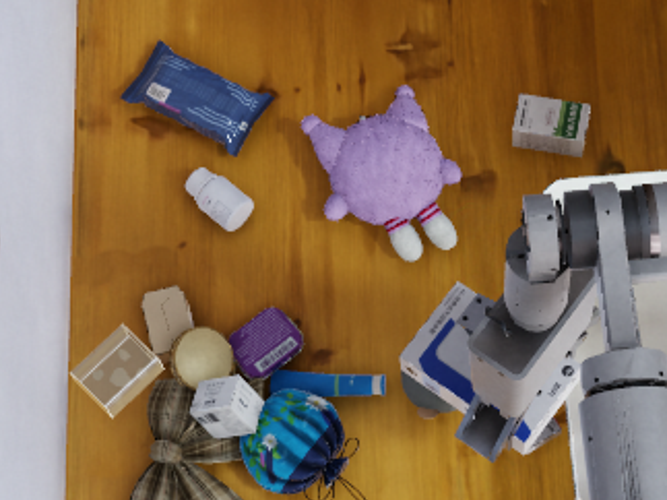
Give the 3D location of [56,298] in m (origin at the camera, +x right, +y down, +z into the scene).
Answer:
(-0.224, 0.039, 1.546)

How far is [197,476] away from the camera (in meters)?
1.513

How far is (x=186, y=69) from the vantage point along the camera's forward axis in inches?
64.14

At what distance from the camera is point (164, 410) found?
1512mm

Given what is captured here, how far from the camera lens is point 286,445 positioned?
4.896 ft

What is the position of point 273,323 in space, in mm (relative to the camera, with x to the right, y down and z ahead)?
(-49, 60, 1552)

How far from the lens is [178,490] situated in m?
1.511

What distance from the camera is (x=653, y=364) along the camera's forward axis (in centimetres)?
104.5

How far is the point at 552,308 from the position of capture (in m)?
1.166

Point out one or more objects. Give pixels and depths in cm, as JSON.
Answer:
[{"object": "clear plastic box", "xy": [116, 354], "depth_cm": 153.6}, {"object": "blue drawstring pouch", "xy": [296, 426], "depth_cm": 149.7}, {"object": "purple plush toy", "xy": [403, 178], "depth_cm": 155.2}, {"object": "dark blue packet", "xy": [232, 127], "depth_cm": 161.2}]

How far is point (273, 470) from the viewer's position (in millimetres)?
1488
